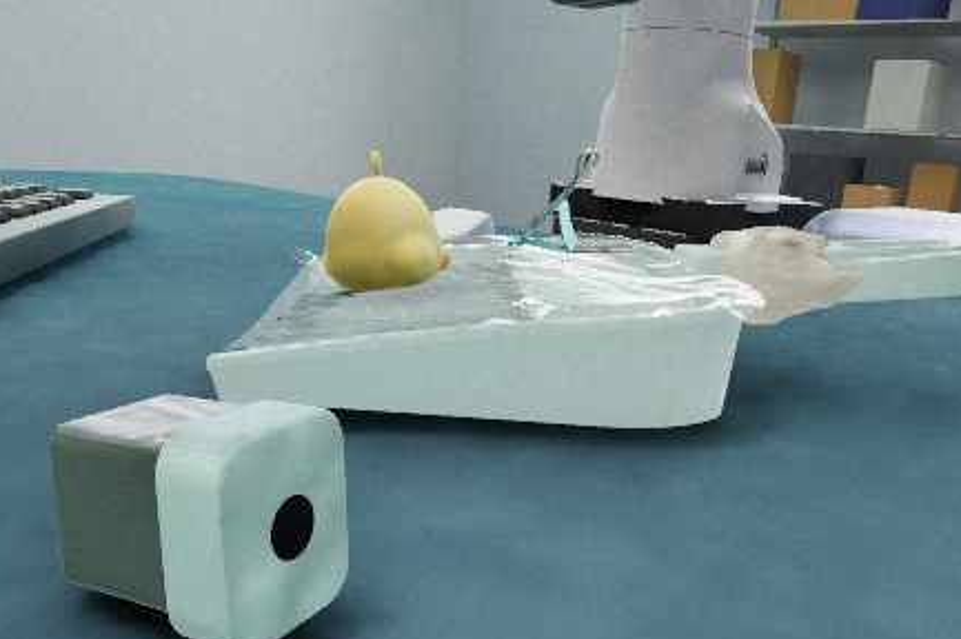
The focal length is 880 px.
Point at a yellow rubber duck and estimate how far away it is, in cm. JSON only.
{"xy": [396, 227], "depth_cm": 23.8}
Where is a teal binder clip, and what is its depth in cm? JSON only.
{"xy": [562, 196], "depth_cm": 28.5}
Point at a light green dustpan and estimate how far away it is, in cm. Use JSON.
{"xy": [542, 338], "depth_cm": 18.9}
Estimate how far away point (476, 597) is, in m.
0.125
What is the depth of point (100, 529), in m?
0.109
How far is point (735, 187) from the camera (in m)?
0.735
